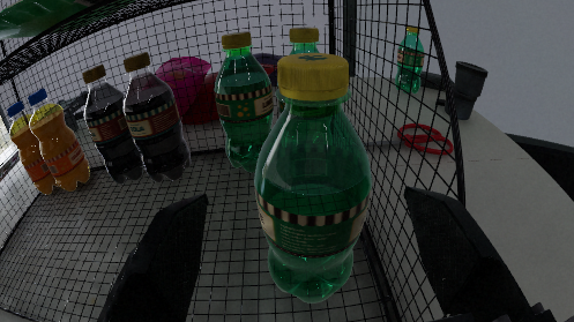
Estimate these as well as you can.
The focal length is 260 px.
The forward offset of the spot at pixel x=120, y=236 from the gripper's fingertips along the approach axis is 3.4 in.
Moving straight along its axis, the tool tip reaches the level of the cola bottle seen at x=161, y=120 after 6.3 in.
Comparing the spot at pixel x=258, y=103 with the orange juice bottle seen at x=68, y=161, the fingertips are nearer to the spot at pixel x=258, y=103.
Compared with the jaws, the cola bottle seen at x=161, y=120 is off to the left.
The spot at pixel x=92, y=194 is positioned to the gripper's left.
